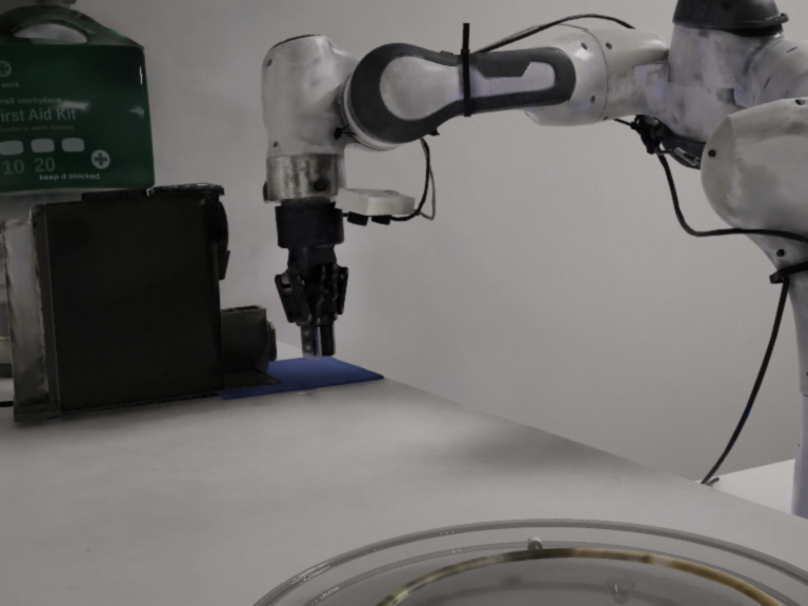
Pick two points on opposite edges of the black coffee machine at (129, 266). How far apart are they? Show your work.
Physical size ≈ 25.6 cm
Edges: (119, 189), (148, 404)
Apparent size = √((148 - 119)² + (404 - 189)²) = 217 px
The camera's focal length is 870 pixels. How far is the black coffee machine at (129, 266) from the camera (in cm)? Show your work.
Distance from the camera = focal length · physical size / apparent size = 870 · 25.6 / 217 = 102.6 cm
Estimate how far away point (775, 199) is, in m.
0.687
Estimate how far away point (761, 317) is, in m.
2.341
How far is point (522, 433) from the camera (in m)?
0.743
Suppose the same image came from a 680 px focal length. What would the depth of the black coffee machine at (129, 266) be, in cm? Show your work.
Distance from the camera = focal length · physical size / apparent size = 680 · 25.6 / 217 = 80.2 cm
